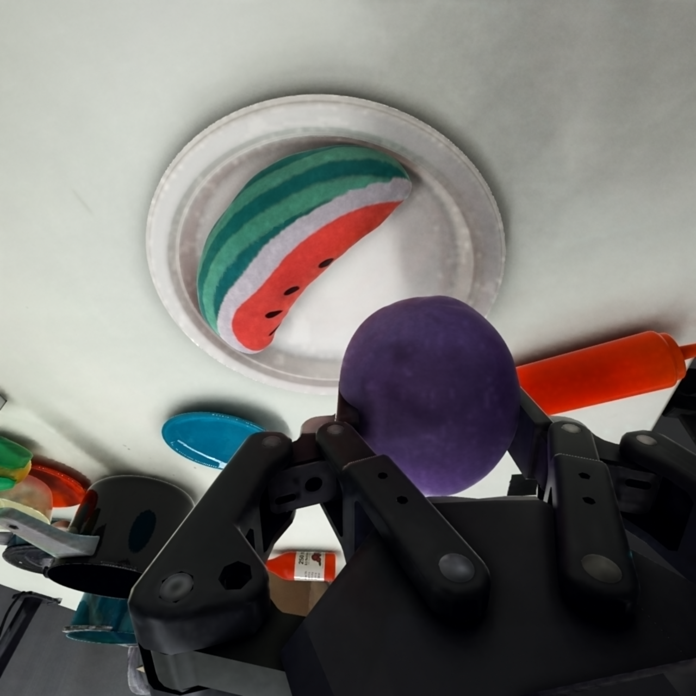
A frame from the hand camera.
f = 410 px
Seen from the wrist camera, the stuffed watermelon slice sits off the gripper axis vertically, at 7.0 cm up.
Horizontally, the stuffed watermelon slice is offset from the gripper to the left.
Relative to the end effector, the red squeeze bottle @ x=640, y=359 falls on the right.
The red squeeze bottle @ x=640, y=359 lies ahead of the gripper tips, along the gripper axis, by 6.4 cm.
